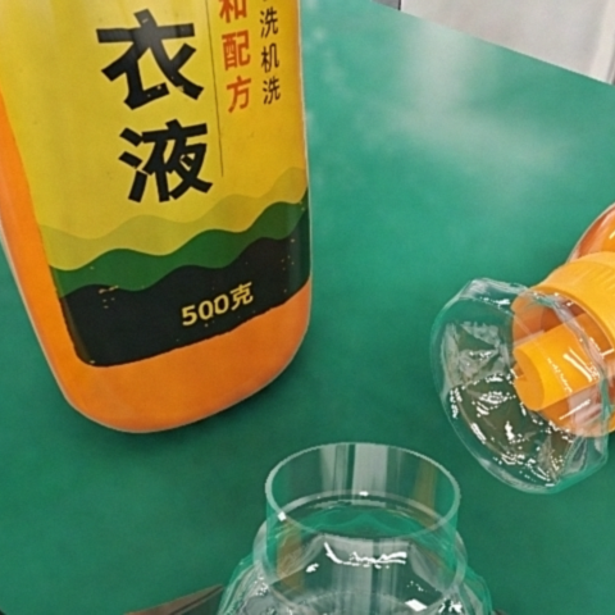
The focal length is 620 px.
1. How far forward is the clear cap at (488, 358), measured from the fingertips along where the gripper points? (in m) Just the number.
0.052
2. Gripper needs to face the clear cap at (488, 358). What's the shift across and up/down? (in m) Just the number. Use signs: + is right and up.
[+0.035, +0.042]
